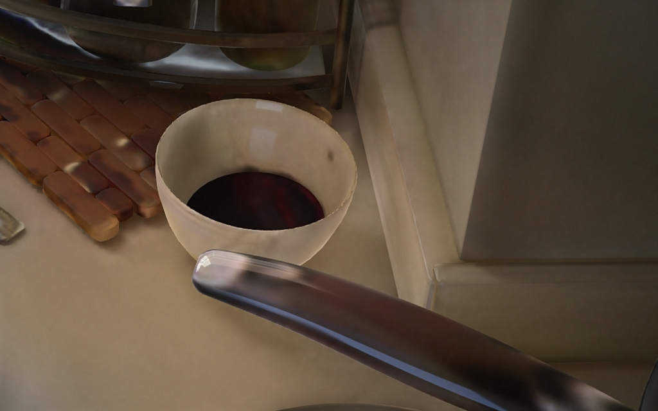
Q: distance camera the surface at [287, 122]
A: About 987 mm.
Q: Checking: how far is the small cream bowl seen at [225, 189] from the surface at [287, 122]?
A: About 45 mm.
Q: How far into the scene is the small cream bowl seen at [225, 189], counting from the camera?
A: About 986 mm.
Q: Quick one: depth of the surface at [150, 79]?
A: About 1045 mm.
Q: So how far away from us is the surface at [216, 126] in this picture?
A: About 986 mm.
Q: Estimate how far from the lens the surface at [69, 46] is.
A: About 1059 mm.
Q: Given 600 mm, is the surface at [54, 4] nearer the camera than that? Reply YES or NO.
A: NO.
